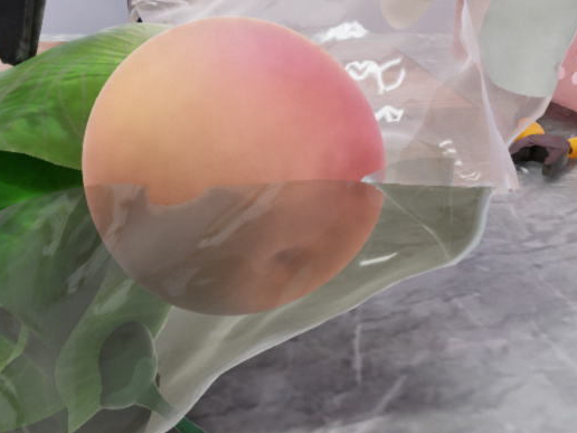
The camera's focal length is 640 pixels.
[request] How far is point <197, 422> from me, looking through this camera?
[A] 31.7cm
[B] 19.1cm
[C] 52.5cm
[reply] B
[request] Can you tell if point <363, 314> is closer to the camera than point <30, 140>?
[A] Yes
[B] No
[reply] B
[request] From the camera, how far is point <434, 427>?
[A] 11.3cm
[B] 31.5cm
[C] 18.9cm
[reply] C
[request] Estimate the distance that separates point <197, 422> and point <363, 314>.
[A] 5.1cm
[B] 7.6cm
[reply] B
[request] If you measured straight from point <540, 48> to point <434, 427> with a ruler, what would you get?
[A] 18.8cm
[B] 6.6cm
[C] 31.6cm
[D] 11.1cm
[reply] D
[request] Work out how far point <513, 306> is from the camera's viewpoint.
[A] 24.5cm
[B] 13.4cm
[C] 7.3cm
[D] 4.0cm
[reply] A
